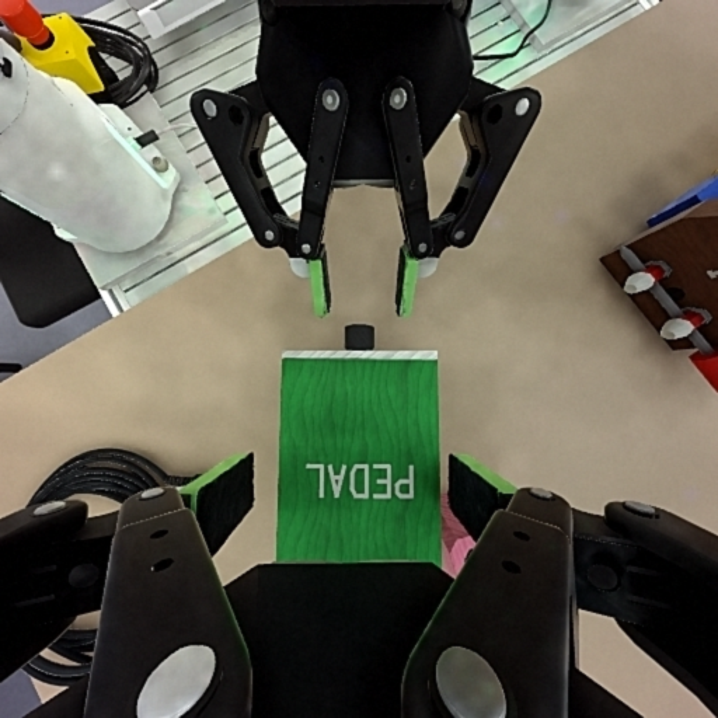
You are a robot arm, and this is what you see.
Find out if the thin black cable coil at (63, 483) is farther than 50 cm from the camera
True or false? False.
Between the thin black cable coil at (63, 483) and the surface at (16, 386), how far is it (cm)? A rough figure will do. 10
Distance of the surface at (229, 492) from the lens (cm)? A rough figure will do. 9
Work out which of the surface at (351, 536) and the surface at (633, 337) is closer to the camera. surface at (351, 536)
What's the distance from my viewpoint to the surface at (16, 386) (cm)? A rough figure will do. 21
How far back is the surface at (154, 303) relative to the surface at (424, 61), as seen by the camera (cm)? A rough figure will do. 13
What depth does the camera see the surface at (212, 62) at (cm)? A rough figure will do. 40
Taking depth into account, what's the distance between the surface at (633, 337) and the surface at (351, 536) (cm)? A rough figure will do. 29
